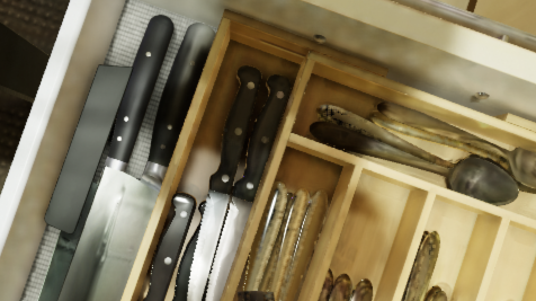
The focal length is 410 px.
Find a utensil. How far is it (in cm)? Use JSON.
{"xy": [484, 188], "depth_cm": 33.8}
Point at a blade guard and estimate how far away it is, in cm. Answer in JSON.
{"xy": [85, 132], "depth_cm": 33.1}
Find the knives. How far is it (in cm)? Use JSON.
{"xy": [297, 267], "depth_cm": 33.0}
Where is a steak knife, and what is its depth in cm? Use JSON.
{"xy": [172, 250], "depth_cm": 33.1}
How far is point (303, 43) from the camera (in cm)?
30.8
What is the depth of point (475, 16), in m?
0.298
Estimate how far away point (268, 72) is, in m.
0.349
